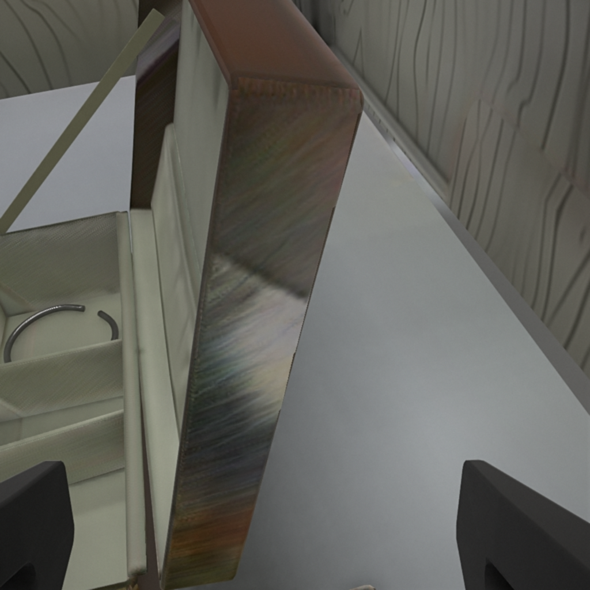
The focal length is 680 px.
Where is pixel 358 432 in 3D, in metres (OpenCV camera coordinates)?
(0.032, 0.069, 0.337)

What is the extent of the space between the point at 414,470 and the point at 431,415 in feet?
0.113

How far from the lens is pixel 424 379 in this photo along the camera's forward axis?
360 mm

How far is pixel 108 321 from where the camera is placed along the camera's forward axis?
40.2 centimetres

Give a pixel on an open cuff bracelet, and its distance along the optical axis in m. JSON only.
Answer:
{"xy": [44, 313], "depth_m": 0.412}

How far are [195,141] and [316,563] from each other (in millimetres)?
184

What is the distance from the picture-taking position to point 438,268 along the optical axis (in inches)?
16.89

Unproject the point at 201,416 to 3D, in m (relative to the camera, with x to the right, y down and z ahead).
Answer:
(-0.024, 0.031, 0.171)

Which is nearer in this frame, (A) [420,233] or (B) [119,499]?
(B) [119,499]

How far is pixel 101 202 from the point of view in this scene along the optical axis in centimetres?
51.6

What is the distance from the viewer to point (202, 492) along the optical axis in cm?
19.2

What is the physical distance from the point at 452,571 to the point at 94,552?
0.153m

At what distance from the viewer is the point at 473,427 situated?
335 millimetres

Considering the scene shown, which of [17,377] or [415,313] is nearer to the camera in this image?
[17,377]

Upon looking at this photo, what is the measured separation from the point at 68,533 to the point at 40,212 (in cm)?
45.1

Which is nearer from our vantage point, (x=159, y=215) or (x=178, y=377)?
(x=178, y=377)

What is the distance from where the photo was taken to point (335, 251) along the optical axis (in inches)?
17.69

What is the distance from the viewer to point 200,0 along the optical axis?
0.480ft
